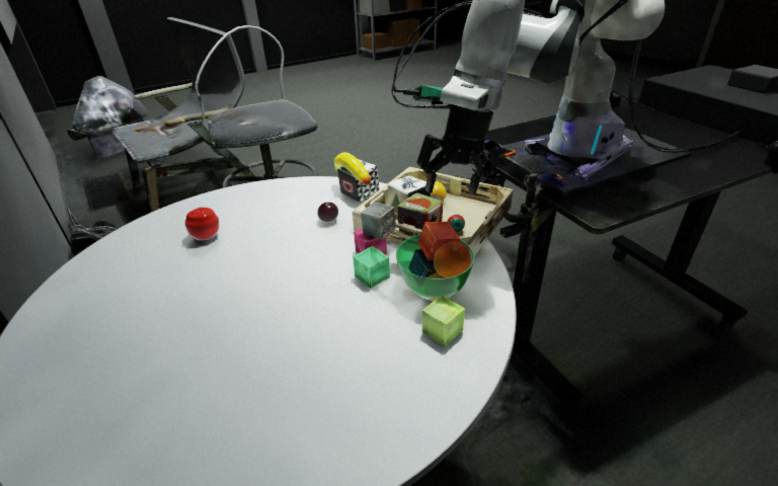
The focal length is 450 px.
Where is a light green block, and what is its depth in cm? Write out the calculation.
Position in the image: (442, 315)
Opposite edges: (431, 337), (453, 302)
Size in the image = sqrt((453 - 431)^2 + (337 - 302)^2) = 41 px
Real size ≈ 7.4 cm
Distance = focal length * real size / size in the image = 450 * 7.4 / 41 = 81.2 cm
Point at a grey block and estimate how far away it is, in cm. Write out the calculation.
Position in the image: (380, 214)
Opposite edges: (378, 202), (378, 238)
Size in the image = 238 - 202 = 36 px
Real size ≈ 8.2 cm
Distance = focal length * real size / size in the image = 450 * 8.2 / 36 = 102.5 cm
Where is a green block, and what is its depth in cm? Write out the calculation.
Position in the image: (370, 269)
Opposite edges: (363, 250), (379, 282)
Size in the image = sqrt((379 - 363)^2 + (282 - 250)^2) = 36 px
Real size ≈ 7.5 cm
Distance = focal length * real size / size in the image = 450 * 7.5 / 36 = 93.8 cm
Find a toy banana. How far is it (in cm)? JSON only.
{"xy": [352, 167], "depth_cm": 115.3}
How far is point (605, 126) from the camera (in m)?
1.146
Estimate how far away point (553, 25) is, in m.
0.730
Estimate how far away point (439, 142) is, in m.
0.780
